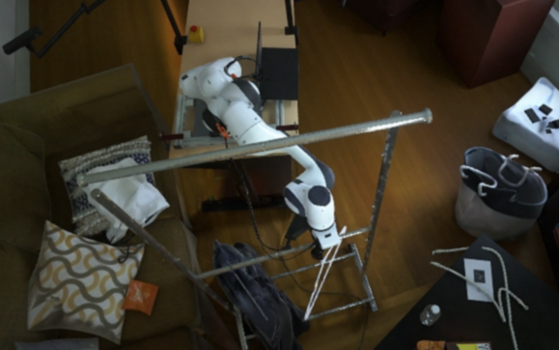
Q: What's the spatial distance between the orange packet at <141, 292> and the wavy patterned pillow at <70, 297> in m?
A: Straight line: 0.29 m.
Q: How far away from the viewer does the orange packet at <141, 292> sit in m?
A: Its depth is about 2.01 m.
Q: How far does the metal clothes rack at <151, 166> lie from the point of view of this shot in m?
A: I'd say 0.97 m.
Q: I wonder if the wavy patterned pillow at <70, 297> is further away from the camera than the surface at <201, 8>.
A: No.
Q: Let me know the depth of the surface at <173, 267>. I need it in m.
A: I'd estimate 2.08 m.
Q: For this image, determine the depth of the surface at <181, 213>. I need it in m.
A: Around 2.39 m.
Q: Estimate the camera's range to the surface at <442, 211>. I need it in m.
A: The camera is 2.53 m from the surface at <442, 211>.
